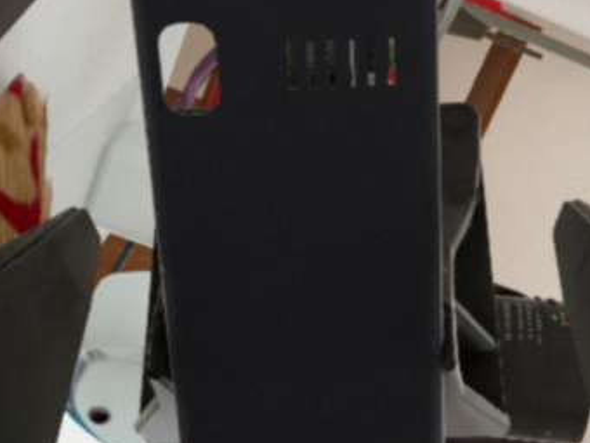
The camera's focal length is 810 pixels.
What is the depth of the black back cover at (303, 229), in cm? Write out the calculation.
True size ≈ 5.1 cm
Edge pixels: (156, 236), (440, 224)
Size in pixels = √((440 − 156)² + (236 − 224)²) = 284 px
Distance from the camera = focal length × true size / size in pixels = 810 × 5.1 / 284 = 14.5 cm
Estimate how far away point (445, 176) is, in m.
0.235
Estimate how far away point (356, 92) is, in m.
0.140
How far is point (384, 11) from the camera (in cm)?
13.7
